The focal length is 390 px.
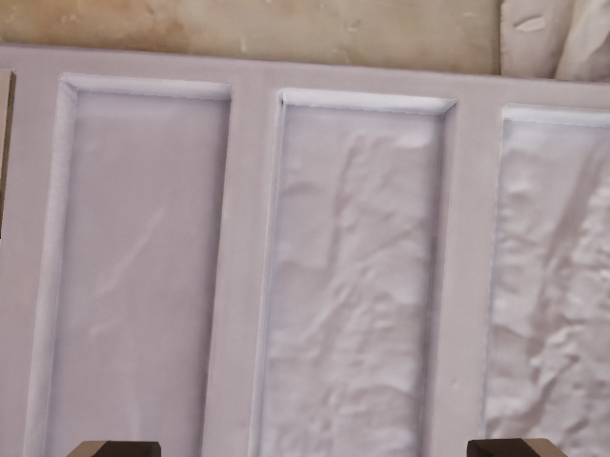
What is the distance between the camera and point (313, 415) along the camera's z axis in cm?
24.1

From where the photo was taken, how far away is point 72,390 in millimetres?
245

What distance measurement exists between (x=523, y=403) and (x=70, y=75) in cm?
34.1

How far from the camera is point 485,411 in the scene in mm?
239

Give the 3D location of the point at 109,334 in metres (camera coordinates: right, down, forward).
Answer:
(-0.123, 0.067, 0.245)

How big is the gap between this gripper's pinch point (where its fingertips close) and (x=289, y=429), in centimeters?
17.7

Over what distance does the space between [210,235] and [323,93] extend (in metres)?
0.111

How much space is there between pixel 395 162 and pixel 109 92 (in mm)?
187

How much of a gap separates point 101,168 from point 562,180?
0.288 metres

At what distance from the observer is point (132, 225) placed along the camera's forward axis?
246mm

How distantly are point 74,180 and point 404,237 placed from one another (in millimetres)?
211

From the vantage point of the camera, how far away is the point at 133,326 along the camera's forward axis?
24.5 centimetres

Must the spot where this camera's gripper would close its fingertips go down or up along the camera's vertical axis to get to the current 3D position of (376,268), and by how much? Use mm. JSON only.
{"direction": "up", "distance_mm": 25}

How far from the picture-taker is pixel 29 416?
0.233m

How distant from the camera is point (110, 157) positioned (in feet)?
0.812

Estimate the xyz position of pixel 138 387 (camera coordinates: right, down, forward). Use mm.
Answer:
(-104, 99, 244)

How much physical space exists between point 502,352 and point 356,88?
184 millimetres

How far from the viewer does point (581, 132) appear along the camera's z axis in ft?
0.789

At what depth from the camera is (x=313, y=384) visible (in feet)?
0.792

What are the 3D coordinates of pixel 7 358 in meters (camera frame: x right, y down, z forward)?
(-0.178, 0.078, 0.232)

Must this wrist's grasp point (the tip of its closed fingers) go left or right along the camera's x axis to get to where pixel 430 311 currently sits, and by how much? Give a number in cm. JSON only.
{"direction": "right", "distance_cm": 7.5}

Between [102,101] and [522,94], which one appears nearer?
[522,94]

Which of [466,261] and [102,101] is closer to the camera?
[466,261]

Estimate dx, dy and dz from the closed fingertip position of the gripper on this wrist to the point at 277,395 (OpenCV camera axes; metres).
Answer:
(-0.019, 0.053, 0.161)
